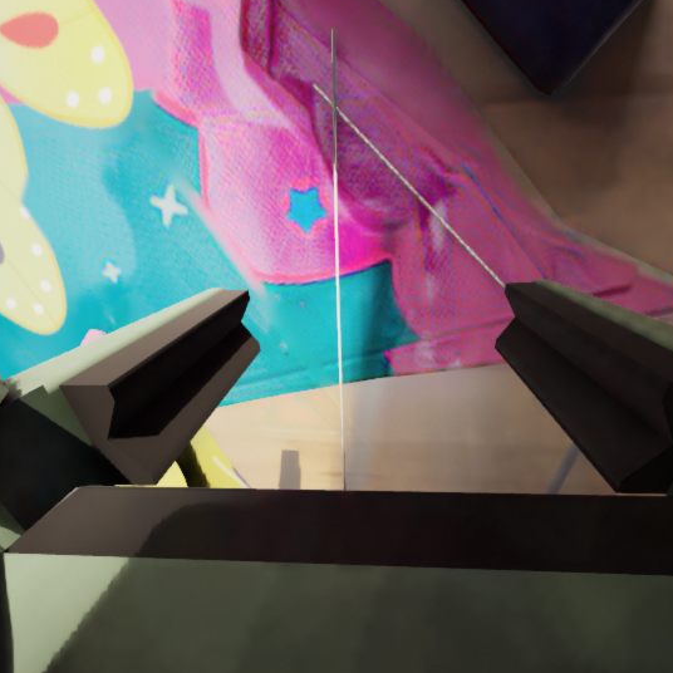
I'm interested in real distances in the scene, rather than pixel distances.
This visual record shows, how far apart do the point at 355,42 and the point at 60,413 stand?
0.638 ft

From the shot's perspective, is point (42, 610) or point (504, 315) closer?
point (42, 610)

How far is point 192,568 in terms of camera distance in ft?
0.065

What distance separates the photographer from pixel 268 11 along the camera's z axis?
5.53 inches

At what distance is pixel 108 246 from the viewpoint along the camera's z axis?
18.9 cm

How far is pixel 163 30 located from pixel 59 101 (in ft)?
0.249

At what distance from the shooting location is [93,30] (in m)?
0.160

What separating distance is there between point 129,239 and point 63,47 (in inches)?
4.18

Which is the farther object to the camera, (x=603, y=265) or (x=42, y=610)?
(x=603, y=265)

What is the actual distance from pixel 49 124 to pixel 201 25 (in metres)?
0.109

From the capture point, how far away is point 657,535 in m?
0.017

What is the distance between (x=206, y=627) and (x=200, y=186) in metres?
0.198

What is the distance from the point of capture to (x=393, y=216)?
0.151 metres

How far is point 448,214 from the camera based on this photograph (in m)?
0.145

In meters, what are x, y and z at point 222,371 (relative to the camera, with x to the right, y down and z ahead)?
(-0.028, 0.008, 0.077)

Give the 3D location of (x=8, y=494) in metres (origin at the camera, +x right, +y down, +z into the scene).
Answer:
(-0.040, 0.019, 0.040)

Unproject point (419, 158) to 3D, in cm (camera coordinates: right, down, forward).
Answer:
(4.7, -9.7, 14.2)

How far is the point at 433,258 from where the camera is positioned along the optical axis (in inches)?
5.98

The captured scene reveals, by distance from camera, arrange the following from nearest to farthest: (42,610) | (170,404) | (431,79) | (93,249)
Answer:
(42,610) < (170,404) < (431,79) < (93,249)

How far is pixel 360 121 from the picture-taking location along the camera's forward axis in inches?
5.64

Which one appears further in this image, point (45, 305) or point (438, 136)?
point (45, 305)

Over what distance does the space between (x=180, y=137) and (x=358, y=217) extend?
0.368ft

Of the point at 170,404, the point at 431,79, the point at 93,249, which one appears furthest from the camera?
the point at 93,249
